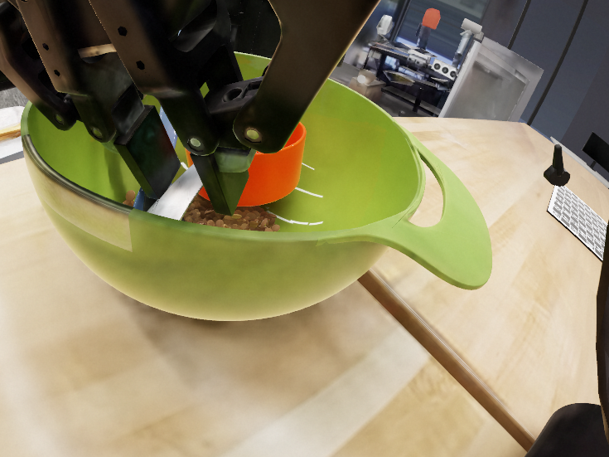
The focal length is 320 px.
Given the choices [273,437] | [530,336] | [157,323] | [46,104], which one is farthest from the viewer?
[530,336]

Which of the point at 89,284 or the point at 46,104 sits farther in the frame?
the point at 89,284

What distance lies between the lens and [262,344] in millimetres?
150

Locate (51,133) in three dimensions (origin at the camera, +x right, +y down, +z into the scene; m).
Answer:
(-0.121, -0.045, 0.116)

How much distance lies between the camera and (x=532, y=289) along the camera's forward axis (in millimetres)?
244

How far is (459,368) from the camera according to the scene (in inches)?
6.66

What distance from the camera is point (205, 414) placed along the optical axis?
0.380ft

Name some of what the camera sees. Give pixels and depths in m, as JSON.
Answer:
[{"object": "calibration board", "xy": [584, 221], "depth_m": 0.450}]

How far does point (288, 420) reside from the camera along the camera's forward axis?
0.124 metres

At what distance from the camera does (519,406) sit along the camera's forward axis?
14.9 centimetres

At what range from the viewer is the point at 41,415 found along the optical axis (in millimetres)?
86

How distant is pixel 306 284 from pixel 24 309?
0.146m

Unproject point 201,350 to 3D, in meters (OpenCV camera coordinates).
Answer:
(-0.048, 0.057, 0.138)

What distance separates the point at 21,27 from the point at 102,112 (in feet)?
0.157

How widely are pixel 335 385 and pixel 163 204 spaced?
0.376 feet

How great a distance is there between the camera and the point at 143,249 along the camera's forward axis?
0.240 feet

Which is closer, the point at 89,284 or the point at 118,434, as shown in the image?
the point at 118,434

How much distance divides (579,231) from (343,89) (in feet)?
1.573
